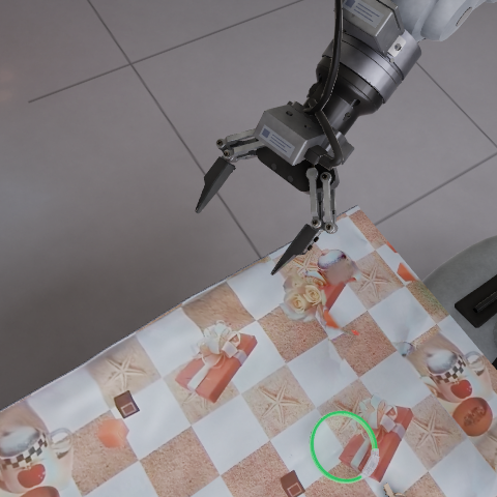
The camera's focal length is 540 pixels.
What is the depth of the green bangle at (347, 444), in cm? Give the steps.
Actual span ≈ 7.9 cm
Edge pixels: (311, 457), (374, 436)
Span in pixels = sqrt((374 - 311)^2 + (457 - 436)^2) = 66 px
Depth = focal length * actual span / span in pixels = 540 * 7.9 / 66 = 64.6 cm
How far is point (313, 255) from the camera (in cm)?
75.4
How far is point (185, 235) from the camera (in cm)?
133.8
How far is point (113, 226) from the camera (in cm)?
132.9
